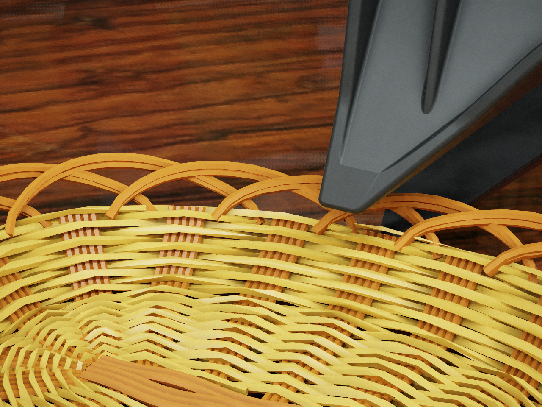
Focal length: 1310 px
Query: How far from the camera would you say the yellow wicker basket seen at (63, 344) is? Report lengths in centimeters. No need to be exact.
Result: Approximately 35 cm.
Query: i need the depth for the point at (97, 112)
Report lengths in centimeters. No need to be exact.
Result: Approximately 53 cm.
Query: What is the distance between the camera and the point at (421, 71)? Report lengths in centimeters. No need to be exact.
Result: Approximately 33 cm.
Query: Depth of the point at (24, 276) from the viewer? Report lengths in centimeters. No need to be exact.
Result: Approximately 37 cm.
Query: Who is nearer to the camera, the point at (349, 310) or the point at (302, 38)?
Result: The point at (349, 310).
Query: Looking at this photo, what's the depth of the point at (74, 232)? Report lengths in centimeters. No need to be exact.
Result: Approximately 38 cm.
